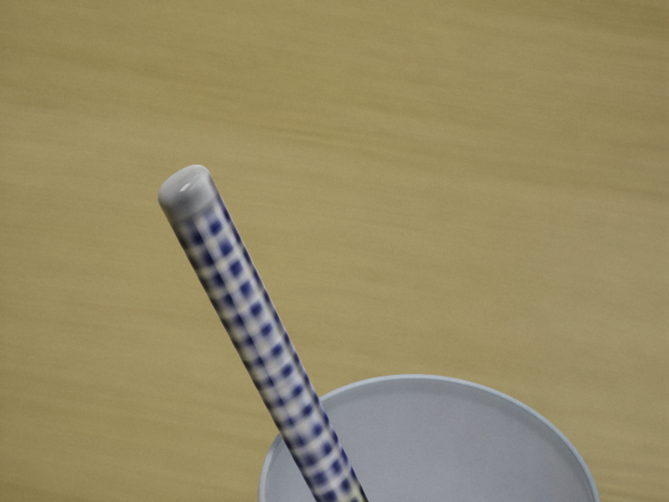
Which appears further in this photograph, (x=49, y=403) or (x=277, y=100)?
(x=277, y=100)

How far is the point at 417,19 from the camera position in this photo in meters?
0.748

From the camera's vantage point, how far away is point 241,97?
70.6 centimetres

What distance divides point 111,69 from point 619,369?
0.692 ft

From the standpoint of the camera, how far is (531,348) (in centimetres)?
62.8

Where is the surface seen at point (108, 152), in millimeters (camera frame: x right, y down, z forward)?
(-75, -32, 678)

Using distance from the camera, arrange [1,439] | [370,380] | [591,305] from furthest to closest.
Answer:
[591,305]
[1,439]
[370,380]

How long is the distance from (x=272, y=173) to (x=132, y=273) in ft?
0.219

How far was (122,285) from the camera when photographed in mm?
633

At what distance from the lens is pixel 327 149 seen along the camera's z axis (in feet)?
2.261

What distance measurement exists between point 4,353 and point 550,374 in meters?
0.164

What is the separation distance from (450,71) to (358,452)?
0.844 ft

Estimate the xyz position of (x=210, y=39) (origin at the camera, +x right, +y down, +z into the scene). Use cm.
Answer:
(-4.4, -7.5, 72.8)

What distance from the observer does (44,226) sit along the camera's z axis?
0.649 meters

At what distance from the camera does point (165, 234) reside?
652 mm

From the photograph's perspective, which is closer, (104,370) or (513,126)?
(104,370)

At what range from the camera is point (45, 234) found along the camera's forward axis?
647mm

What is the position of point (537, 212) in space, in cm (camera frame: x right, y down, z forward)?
(6.7, -1.3, 67.5)

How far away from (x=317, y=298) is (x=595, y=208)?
105 mm

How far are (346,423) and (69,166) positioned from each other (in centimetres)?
21.7

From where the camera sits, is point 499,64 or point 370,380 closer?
point 370,380

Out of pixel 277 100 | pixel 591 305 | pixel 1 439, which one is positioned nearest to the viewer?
pixel 1 439

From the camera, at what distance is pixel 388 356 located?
62.0 centimetres
